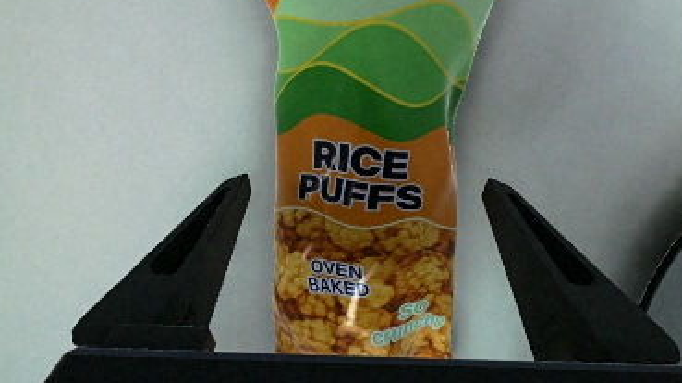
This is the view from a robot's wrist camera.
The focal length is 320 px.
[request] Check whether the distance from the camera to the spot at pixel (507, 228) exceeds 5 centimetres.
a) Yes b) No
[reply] a
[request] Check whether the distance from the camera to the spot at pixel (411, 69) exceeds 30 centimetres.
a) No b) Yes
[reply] a
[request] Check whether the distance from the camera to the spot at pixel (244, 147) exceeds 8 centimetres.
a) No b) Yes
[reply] b
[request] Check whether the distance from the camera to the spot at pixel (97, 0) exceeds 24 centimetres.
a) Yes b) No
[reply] b
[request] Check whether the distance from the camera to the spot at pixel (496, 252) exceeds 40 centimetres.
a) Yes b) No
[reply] b
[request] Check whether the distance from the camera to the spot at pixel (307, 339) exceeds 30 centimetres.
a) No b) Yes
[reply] a
